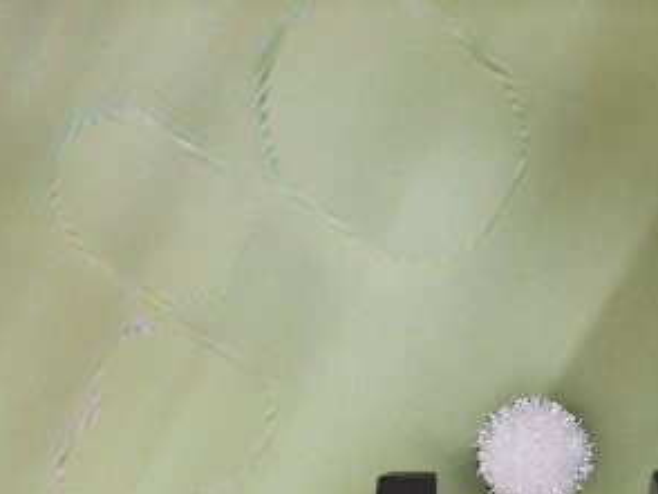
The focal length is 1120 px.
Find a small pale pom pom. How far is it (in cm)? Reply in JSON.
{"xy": [518, 468], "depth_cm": 17.0}
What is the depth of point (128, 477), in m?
0.186
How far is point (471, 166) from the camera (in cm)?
17.9
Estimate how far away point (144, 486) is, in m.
0.187
